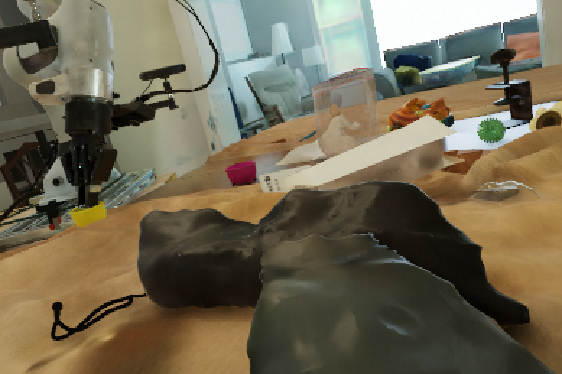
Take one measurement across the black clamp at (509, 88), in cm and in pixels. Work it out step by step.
Actual size ≈ 13.1 cm
Opposite edges: (493, 53), (525, 123)
Size in the image = sqrt((525 - 493)^2 + (123 - 53)^2) = 77 px
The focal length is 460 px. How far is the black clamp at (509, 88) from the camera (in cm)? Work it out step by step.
Depth = focal length * actual size / size in the image = 460 * 13.1 / 77 = 78.3 cm
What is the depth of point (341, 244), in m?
0.286
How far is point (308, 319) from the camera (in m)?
0.223
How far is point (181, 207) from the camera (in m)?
0.671
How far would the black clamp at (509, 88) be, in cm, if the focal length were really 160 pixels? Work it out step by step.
Depth = focal length * actual size / size in the image = 160 * 13.1 / 77 = 27.2 cm
